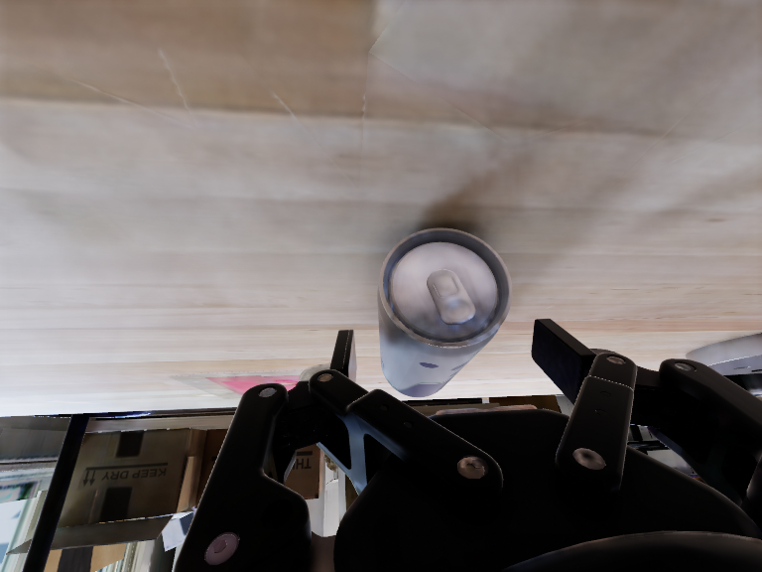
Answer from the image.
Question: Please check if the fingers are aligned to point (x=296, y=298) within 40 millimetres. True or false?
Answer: false

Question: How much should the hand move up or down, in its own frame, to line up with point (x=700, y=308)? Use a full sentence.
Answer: The up/down offset of point (x=700, y=308) from the tool axis, in gripper coordinates, is 19 millimetres down.

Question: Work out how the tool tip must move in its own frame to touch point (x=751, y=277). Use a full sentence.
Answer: To touch point (x=751, y=277), the robot must shift its gripper 201 millimetres right, 17 millimetres up and 34 millimetres forward.

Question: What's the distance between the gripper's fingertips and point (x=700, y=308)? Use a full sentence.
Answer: The gap between the jaw tips and point (x=700, y=308) is about 229 millimetres.

